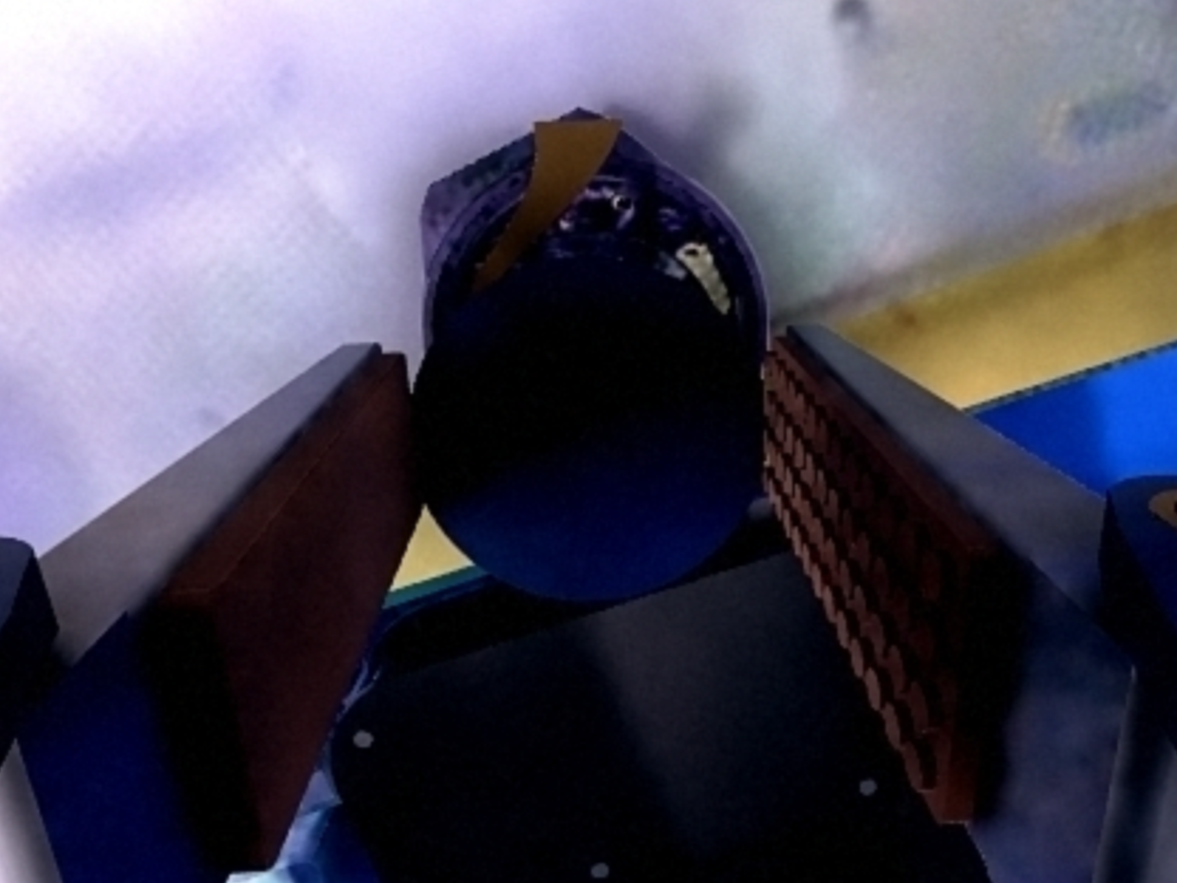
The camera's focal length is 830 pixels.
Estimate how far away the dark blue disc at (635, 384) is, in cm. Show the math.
Actual size ~ 3.9 cm
Edges: (461, 304), (763, 444)
Size in the image = sqrt((763 - 461)**2 + (444 - 304)**2) = 333 px
Distance = focal length * actual size / size in the image = 830 * 3.9 / 333 = 9.7 cm
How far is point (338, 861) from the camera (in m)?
0.660
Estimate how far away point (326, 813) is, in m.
0.679
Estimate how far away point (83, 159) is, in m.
0.112
